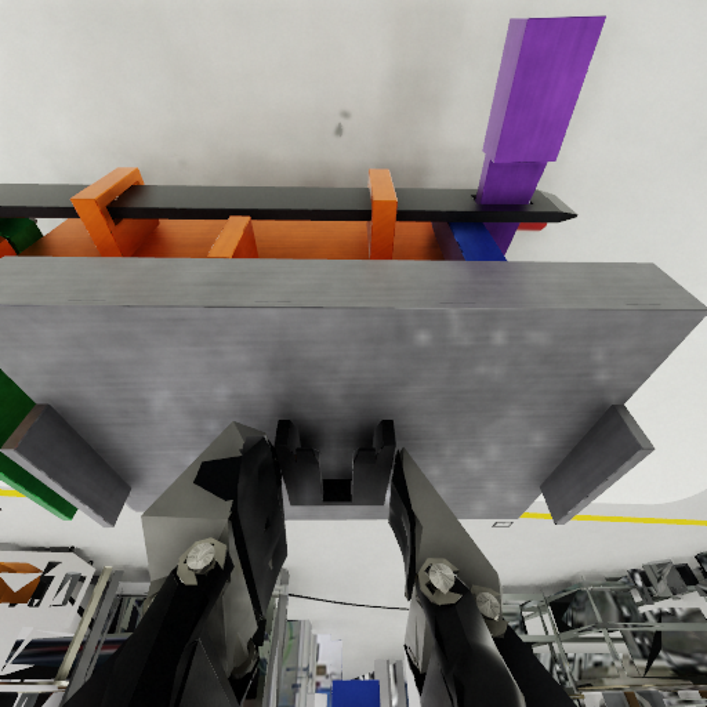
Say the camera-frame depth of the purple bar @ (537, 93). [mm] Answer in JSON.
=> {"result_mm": 100}
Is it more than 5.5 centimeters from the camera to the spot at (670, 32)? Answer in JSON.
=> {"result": true}
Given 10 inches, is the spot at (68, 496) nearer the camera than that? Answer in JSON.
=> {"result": true}
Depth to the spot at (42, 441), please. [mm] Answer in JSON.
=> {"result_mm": 98}
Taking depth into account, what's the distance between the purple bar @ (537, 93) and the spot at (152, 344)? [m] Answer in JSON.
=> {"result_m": 0.13}
